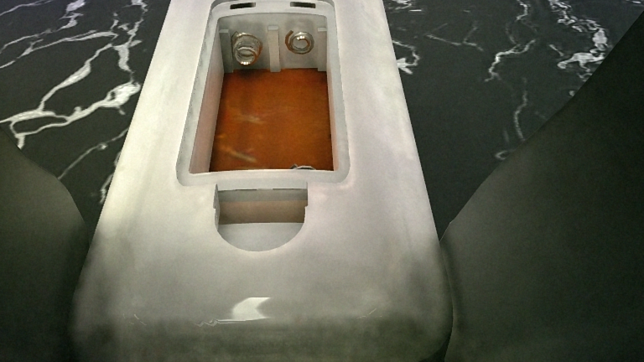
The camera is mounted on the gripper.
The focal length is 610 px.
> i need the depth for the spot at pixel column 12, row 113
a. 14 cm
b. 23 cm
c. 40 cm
b
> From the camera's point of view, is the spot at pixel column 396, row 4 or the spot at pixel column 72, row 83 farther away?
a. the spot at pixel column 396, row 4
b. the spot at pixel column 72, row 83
a
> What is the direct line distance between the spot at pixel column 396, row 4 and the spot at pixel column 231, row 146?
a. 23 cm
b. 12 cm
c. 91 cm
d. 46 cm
a
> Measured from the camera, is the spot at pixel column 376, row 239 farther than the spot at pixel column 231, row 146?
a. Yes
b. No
b
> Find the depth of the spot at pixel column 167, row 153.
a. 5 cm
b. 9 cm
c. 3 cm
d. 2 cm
b
